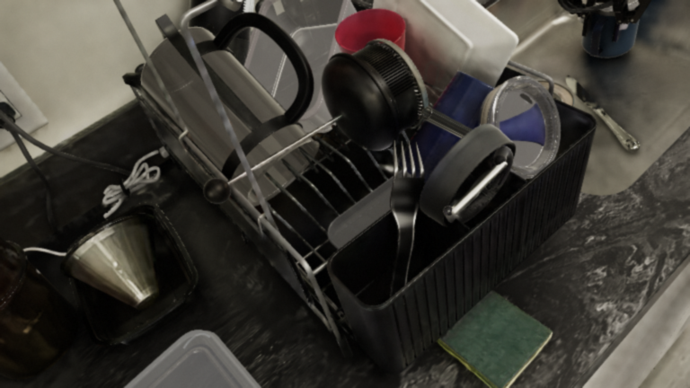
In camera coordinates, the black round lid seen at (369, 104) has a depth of 44.7 centimeters.
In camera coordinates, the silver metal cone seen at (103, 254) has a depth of 54.4 centimeters.
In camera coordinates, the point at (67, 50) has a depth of 62.1 centimeters.
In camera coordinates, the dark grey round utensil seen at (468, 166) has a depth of 35.4 centimeters.
